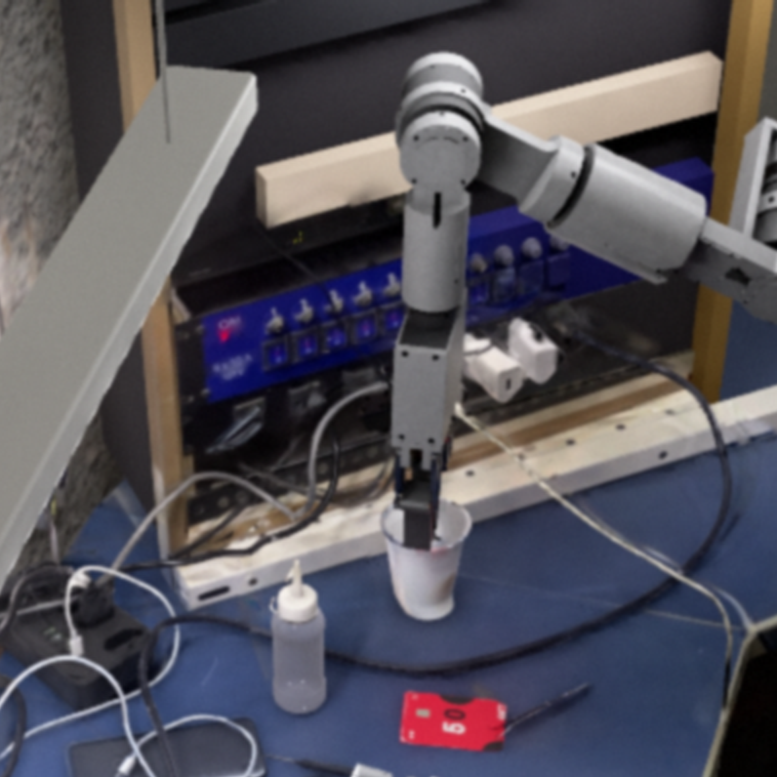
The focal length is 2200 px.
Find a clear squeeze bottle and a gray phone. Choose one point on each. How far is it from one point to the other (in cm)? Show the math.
Clear squeeze bottle: pixel (308, 691), depth ≈ 181.7 cm
Gray phone: pixel (95, 765), depth ≈ 179.8 cm
Difference in the image plane ≈ 18.6 cm
Depth difference = 181.7 − 179.8 = 1.9 cm
Distance = √(difference in the image plane² + depth difference²) = √(18.6² + 1.9²) = 18.7 cm
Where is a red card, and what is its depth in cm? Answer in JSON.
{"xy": [460, 724], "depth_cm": 180.6}
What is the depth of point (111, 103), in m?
1.757
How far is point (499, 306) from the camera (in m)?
1.917
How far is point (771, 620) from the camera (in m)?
1.877
